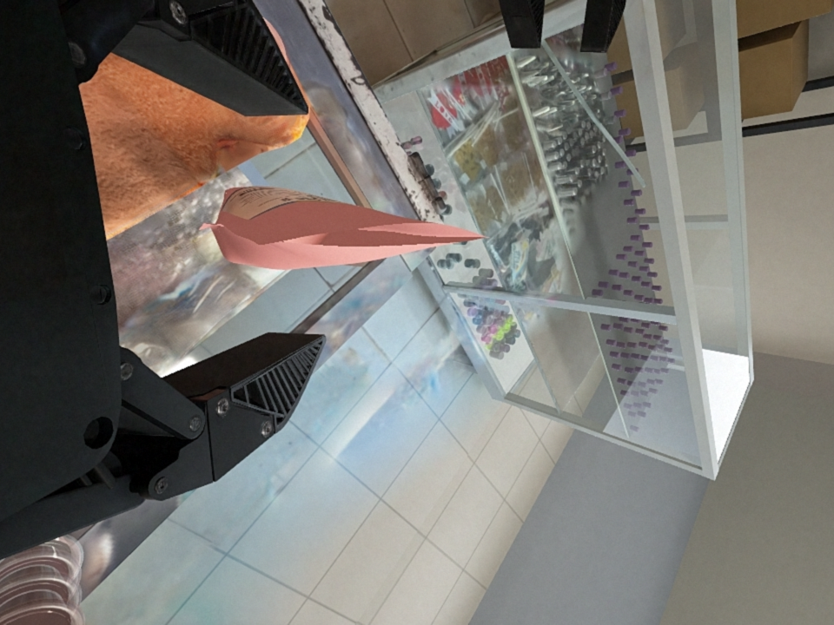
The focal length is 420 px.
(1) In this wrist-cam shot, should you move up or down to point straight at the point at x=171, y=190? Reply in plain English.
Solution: In the camera picture, the vertical way to aim at the point at x=171, y=190 is up.
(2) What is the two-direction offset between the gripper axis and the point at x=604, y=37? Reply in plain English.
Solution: In the gripper frame, pointing the fingers straight at the point at x=604, y=37 calls for a shift of 0.176 m to the right and 0.176 m up.
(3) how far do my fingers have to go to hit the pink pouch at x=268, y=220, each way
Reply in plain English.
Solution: For the tool tip to get to the pink pouch, move it 0.037 m to the left, 0.006 m up and 0.033 m forward.
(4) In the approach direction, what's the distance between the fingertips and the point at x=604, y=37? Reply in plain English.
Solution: The forward offset of the point at x=604, y=37 from the gripper's fingertips along the tool axis is 0.248 m.
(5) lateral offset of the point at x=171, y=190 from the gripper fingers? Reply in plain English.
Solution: The TCP must translate sideways to align with the point at x=171, y=190, by 0.148 m to the left.
